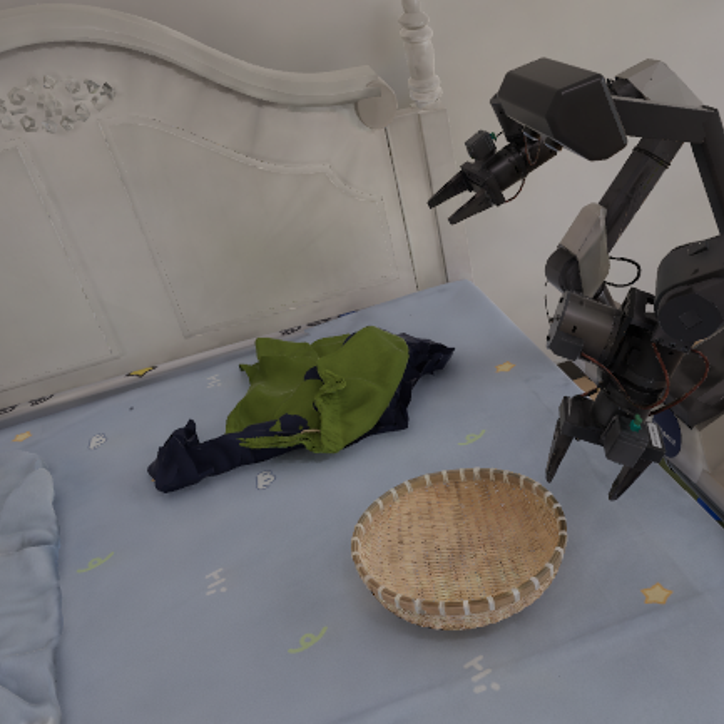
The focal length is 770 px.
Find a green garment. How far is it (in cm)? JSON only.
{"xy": [351, 368], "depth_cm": 136.0}
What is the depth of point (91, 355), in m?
1.653
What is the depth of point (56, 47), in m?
1.372
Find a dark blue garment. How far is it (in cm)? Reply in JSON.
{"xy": [196, 465], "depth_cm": 130.6}
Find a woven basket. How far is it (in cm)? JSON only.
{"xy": [412, 602], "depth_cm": 89.7}
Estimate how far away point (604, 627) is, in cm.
92.6
